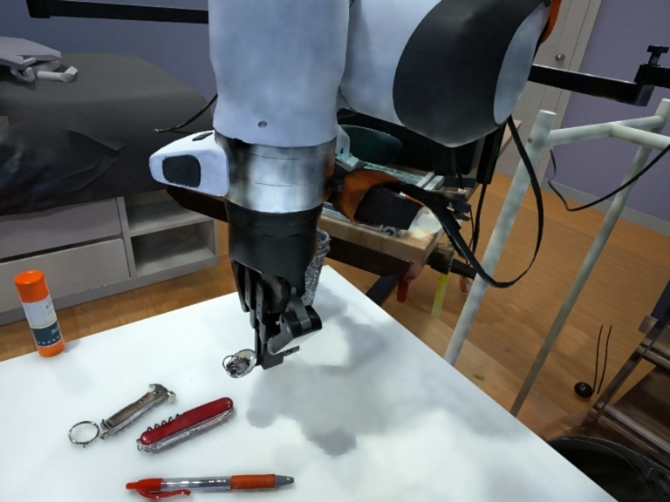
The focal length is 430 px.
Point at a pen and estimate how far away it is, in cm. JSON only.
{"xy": [232, 483], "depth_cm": 37.9}
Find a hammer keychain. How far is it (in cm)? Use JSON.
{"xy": [126, 417], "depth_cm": 42.6}
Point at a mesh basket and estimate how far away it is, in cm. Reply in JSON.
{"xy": [326, 249], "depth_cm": 55.2}
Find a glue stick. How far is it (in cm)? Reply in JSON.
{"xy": [43, 312], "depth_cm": 47.6}
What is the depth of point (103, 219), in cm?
165.8
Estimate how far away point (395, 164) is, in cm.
108.6
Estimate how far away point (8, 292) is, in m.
1.568
